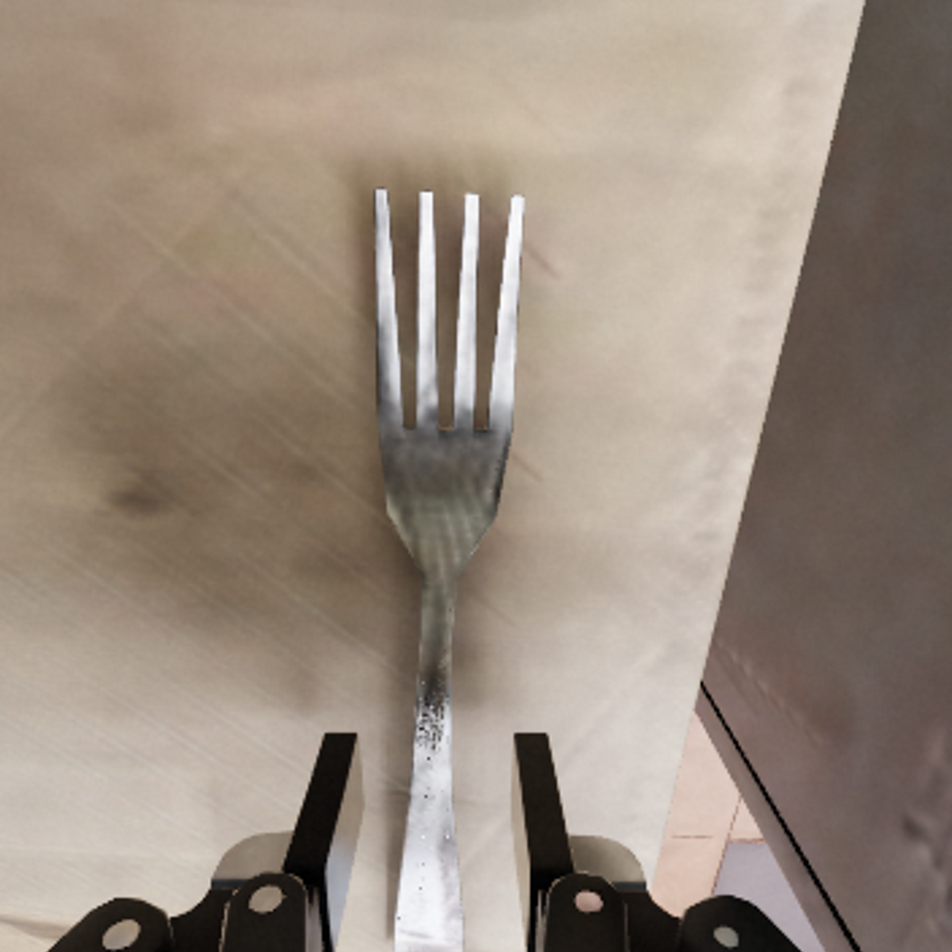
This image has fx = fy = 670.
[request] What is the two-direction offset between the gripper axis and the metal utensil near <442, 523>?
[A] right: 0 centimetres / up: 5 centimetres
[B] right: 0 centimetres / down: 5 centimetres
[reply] [A]
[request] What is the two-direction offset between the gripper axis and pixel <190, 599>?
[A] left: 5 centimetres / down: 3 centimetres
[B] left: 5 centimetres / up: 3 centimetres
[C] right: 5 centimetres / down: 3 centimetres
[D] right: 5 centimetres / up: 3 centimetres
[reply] [B]
